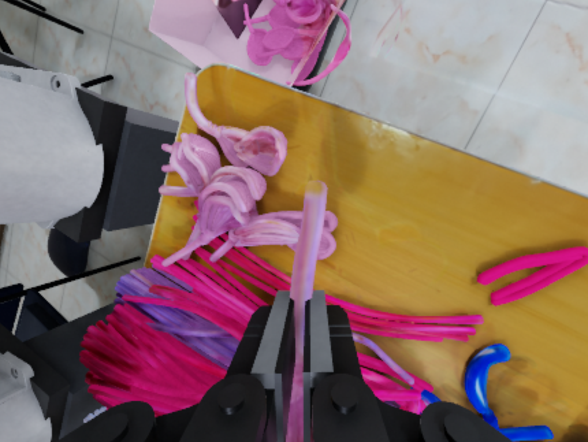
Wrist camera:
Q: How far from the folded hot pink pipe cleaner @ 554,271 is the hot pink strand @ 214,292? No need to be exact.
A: 0.27 m.
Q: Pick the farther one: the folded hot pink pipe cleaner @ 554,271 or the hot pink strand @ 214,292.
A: The hot pink strand.
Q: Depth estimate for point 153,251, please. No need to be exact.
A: 0.31 m.
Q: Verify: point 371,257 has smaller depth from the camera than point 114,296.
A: Yes.
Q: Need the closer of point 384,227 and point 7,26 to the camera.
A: Point 384,227.
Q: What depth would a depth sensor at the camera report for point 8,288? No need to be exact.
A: 0.69 m.
